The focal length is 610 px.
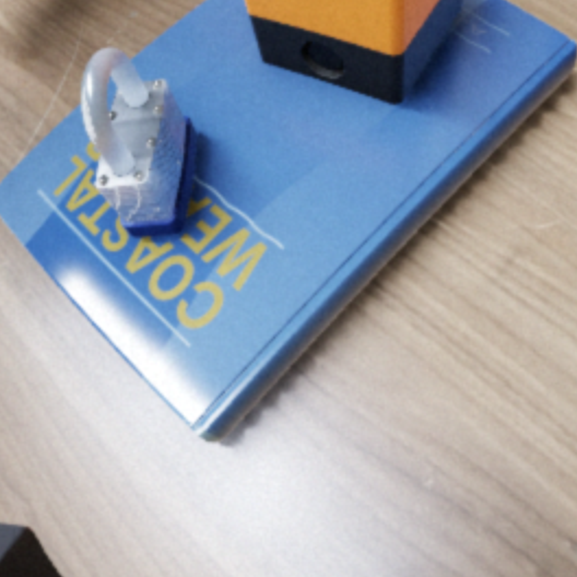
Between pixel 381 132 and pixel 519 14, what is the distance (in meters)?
0.100

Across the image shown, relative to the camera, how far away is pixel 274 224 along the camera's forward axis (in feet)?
0.789

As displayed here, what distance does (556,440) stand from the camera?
0.213 m

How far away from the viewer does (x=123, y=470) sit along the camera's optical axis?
0.788 ft

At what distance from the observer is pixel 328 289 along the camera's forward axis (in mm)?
227

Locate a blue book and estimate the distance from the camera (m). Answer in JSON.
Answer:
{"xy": [245, 280], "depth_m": 0.234}

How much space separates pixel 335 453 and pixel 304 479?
1.6 cm

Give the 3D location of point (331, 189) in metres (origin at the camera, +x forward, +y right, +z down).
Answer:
(0.242, 0.016, -0.040)

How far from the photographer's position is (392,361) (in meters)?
0.237

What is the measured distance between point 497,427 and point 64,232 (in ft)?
0.647

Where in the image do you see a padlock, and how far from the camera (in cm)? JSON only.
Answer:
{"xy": [158, 195], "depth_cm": 22.2}

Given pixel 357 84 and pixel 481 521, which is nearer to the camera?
pixel 481 521

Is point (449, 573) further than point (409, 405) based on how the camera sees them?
No

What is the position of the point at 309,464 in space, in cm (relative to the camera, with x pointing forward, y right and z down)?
(22.8, 0.7, 6.7)

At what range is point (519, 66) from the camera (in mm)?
251

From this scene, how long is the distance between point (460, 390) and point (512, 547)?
6.4cm

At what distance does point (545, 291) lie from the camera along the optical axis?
0.774ft

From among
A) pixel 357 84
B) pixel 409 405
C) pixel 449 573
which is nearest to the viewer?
pixel 449 573

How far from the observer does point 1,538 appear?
0.175 feet
